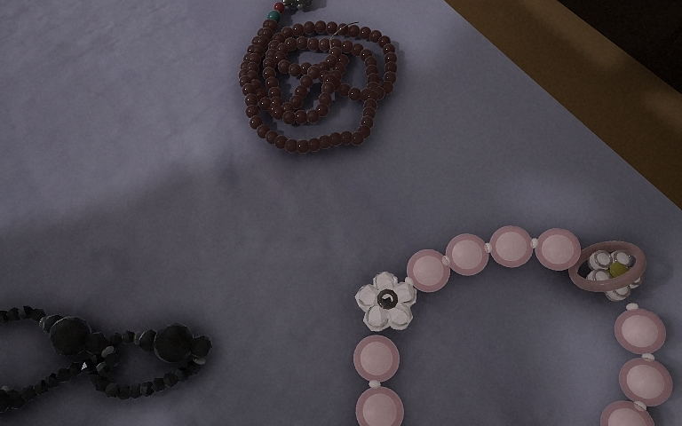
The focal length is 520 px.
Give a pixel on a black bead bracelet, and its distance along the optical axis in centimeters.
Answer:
(71,331), 14.4 centimeters

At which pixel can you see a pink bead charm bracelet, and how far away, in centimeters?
(558, 242), 15.0 centimeters

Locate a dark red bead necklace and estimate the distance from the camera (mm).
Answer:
[247, 82], 186 mm

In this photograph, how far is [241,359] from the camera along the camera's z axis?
0.493 feet

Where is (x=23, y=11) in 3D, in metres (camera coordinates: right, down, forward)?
(-0.127, -0.081, 0.210)

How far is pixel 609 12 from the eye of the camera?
1.171 metres

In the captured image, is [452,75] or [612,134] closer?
[452,75]

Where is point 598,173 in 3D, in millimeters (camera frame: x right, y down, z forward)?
(87, -13, 177)

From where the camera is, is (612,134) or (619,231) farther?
(612,134)

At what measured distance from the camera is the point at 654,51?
1135 mm

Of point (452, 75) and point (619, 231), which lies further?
point (452, 75)

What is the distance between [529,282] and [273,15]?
13.5 centimetres

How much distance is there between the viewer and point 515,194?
0.174 metres

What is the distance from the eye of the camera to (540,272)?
0.531 ft

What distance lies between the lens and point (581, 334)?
6.05 inches

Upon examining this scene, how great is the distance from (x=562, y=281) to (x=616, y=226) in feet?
0.092

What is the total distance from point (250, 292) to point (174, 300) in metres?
0.023

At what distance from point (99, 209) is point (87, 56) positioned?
0.068 meters

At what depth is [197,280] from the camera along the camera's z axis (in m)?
0.161

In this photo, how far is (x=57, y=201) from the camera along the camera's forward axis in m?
0.172
